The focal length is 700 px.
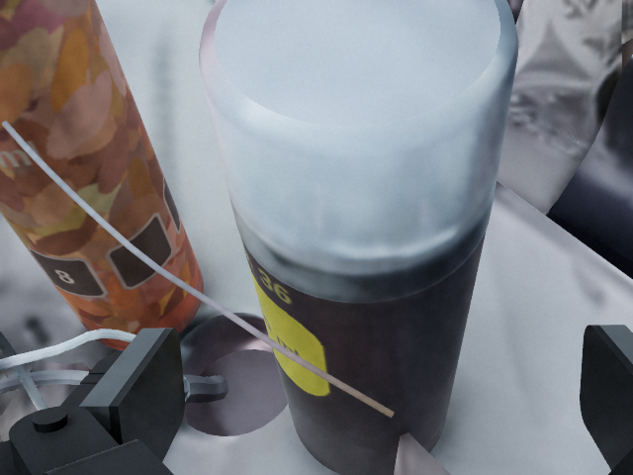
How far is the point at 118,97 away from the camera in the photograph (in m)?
0.225

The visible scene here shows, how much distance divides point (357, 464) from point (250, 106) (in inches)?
6.94

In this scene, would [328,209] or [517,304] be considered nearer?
[328,209]

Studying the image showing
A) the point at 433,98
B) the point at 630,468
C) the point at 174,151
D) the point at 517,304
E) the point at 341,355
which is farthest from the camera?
the point at 174,151

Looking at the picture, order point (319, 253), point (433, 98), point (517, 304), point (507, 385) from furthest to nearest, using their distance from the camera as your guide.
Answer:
point (517, 304) > point (507, 385) > point (319, 253) > point (433, 98)

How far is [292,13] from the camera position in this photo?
0.141 meters

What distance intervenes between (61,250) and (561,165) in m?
0.362

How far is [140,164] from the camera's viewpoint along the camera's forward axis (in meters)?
0.248

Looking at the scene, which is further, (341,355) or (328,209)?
(341,355)

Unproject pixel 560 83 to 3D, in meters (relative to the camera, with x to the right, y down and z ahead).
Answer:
(0.165, -0.104, 0.473)

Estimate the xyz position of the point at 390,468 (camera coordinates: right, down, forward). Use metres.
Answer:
(0.028, 0.089, 0.268)

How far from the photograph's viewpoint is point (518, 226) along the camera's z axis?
34.4 cm

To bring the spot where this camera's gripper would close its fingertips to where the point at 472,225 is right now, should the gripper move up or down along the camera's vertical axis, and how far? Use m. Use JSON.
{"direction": "up", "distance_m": 0.029}

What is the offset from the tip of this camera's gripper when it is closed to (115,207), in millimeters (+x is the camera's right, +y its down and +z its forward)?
(-84, -37, 90)

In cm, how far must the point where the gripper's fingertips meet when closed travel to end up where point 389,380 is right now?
4.8

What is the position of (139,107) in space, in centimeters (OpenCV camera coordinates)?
(-10.4, -7.7, 41.2)

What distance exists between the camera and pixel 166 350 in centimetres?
14.1

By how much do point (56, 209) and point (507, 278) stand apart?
202 millimetres

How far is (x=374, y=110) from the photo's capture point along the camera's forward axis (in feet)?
0.405

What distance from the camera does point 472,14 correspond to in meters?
0.136

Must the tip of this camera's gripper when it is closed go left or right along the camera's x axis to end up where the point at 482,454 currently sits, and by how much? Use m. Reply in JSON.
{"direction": "right", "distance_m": 0.053}

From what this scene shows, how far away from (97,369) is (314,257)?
0.162ft

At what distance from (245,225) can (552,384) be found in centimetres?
19.0

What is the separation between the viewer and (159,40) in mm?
447

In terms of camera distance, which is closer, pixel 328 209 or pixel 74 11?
pixel 328 209

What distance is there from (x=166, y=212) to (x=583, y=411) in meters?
0.180

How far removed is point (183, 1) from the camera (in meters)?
0.468
